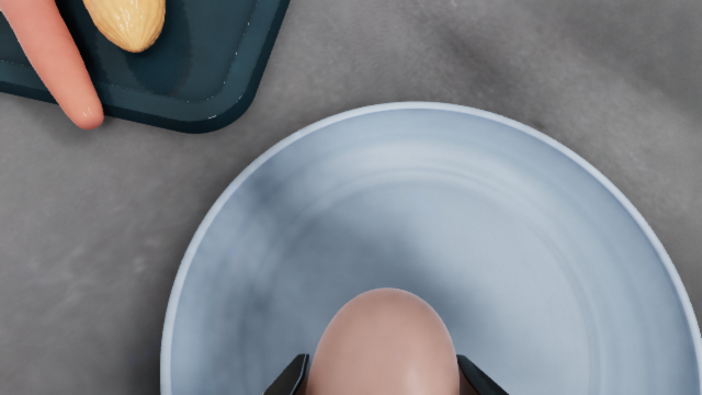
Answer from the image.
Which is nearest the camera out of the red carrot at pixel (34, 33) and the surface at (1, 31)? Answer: It's the red carrot at pixel (34, 33).
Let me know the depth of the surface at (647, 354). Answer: The surface at (647, 354) sits about 6.6 inches away.
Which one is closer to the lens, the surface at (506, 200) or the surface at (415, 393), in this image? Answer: It's the surface at (415, 393).
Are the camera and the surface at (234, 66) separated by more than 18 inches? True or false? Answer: False.
